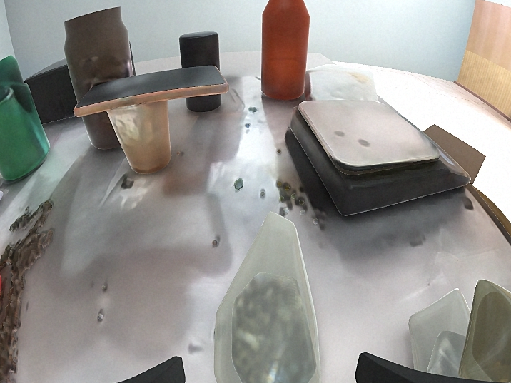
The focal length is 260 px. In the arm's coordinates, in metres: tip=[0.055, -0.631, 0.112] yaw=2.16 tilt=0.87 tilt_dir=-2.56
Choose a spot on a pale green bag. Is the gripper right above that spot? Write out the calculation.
Pale green bag: pixel (256, 314)
Where the gripper would land: (268, 379)
Gap right in the image ≈ -0.006 m
Gap up in the image ≈ 0.038 m
Image right, in the arm's axes = (cos(yaw), sin(yaw)) = (cos(2.16), sin(2.16)) = (-0.556, 0.831)
Image up, in the arm's axes = (-sin(yaw), cos(yaw)) = (-0.831, -0.556)
Move = gap right × image right + gap up × image up = -0.006 × (-0.556, 0.831) + 0.038 × (-0.831, -0.556) = (-0.028, -0.026) m
Goal = tip + move = (0.055, -0.631) + (-0.028, -0.026) = (0.027, -0.657) m
Length of the move = √((-0.028)² + (-0.026)²) = 0.038 m
Lined up (within 0.02 m)? 0.038 ≥ 0.02, so no
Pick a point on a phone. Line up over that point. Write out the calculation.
Phone: pixel (145, 86)
Where the gripper would land: (268, 379)
Gap right in the image ≈ -0.121 m
Gap up in the image ≈ 0.227 m
Image right, in the arm's axes = (cos(yaw), sin(yaw)) = (cos(2.16), sin(2.16)) = (-0.556, 0.831)
Image up, in the arm's axes = (-sin(yaw), cos(yaw)) = (-0.831, -0.556)
Move = gap right × image right + gap up × image up = -0.121 × (-0.556, 0.831) + 0.227 × (-0.831, -0.556) = (-0.121, -0.227) m
Goal = tip + move = (0.055, -0.631) + (-0.121, -0.227) = (-0.066, -0.858) m
Length of the move = √((-0.121)² + (-0.227)²) = 0.257 m
Already lined up (within 0.02 m)? 0.257 ≥ 0.02, so no
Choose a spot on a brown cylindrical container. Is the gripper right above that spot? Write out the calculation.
Brown cylindrical container: pixel (88, 38)
Where the gripper would land: (268, 379)
Gap right in the image ≈ -0.203 m
Gap up in the image ≈ 0.262 m
Image right, in the arm's axes = (cos(yaw), sin(yaw)) = (cos(2.16), sin(2.16)) = (-0.556, 0.831)
Image up, in the arm's axes = (-sin(yaw), cos(yaw)) = (-0.831, -0.556)
Move = gap right × image right + gap up × image up = -0.203 × (-0.556, 0.831) + 0.262 × (-0.831, -0.556) = (-0.105, -0.314) m
Goal = tip + move = (0.055, -0.631) + (-0.105, -0.314) = (-0.050, -0.945) m
Length of the move = √((-0.105)² + (-0.314)²) = 0.331 m
Lined up (within 0.02 m)? 0.331 ≥ 0.02, so no
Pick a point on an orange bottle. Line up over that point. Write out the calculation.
Orange bottle: pixel (282, 49)
Where the gripper would land: (268, 379)
Gap right in the image ≈ 0.032 m
Gap up in the image ≈ 0.418 m
Image right, in the arm's axes = (cos(yaw), sin(yaw)) = (cos(2.16), sin(2.16)) = (-0.556, 0.831)
Image up, in the arm's axes = (-sin(yaw), cos(yaw)) = (-0.831, -0.556)
Move = gap right × image right + gap up × image up = 0.032 × (-0.556, 0.831) + 0.418 × (-0.831, -0.556) = (-0.365, -0.206) m
Goal = tip + move = (0.055, -0.631) + (-0.365, -0.206) = (-0.310, -0.837) m
Length of the move = √((-0.365)² + (-0.206)²) = 0.419 m
Already lined up (within 0.02 m)? 0.419 ≥ 0.02, so no
